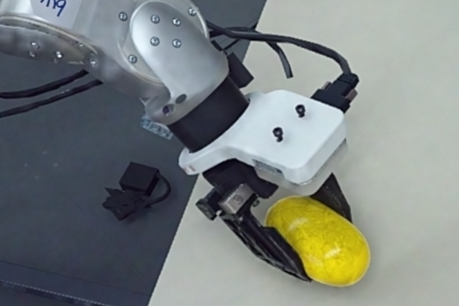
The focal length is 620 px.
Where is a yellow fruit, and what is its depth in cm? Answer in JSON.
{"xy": [326, 235], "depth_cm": 39.7}
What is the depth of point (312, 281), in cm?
42.6
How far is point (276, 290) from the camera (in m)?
0.424
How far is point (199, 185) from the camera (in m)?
0.475
